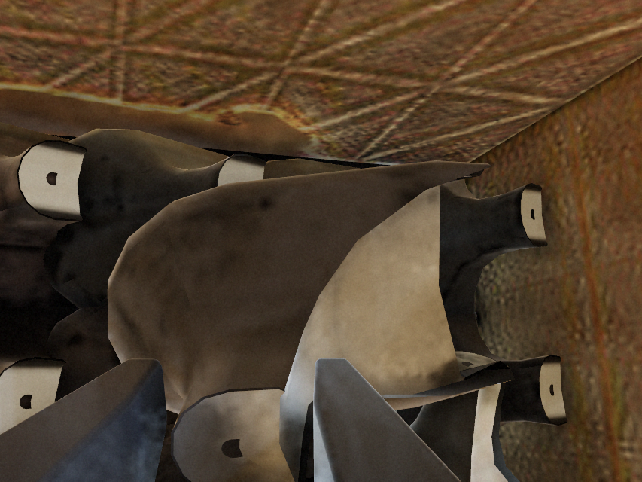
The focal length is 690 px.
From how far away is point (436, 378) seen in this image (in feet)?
0.39

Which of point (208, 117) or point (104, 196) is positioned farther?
point (208, 117)

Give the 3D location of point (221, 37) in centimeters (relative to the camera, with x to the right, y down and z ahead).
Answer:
(-2.1, -4.3, 14.6)

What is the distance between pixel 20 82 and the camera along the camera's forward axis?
0.17m

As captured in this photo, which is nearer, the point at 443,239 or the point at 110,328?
the point at 110,328

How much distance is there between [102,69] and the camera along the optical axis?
6.29 inches

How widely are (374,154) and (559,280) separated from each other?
6.7cm

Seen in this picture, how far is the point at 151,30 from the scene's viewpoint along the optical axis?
0.14m

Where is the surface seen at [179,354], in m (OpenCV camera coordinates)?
(-0.020, 0.016, 0.096)

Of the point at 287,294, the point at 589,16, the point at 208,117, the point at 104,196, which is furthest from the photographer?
the point at 208,117

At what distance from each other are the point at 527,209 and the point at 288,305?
0.324 ft

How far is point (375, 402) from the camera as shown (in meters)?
0.07

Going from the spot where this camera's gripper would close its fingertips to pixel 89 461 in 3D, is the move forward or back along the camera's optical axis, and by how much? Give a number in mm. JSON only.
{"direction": "back", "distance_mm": 26}

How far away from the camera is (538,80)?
16.5cm

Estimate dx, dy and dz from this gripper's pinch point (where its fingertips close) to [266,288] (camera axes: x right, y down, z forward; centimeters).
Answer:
(0.4, -1.4, 0.7)

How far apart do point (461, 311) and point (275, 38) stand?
10.1cm

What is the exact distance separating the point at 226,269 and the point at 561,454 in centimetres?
11.9

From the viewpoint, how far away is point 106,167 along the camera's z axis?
6.42 inches

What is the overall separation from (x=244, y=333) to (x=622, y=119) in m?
0.11

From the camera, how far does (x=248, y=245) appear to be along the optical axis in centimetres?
10.4

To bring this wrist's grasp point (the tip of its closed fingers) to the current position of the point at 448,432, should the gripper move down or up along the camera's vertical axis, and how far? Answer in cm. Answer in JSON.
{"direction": "down", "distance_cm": 1.9}

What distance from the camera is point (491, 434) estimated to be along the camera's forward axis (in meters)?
0.15

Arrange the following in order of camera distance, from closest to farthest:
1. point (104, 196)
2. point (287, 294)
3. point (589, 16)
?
point (287, 294) < point (589, 16) < point (104, 196)

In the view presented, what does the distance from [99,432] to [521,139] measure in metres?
0.16

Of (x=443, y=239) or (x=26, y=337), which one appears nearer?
(x=26, y=337)

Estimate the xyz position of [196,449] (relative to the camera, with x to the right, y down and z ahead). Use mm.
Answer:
(-14, 24, 78)

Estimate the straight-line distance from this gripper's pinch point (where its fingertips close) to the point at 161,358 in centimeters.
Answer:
1.5
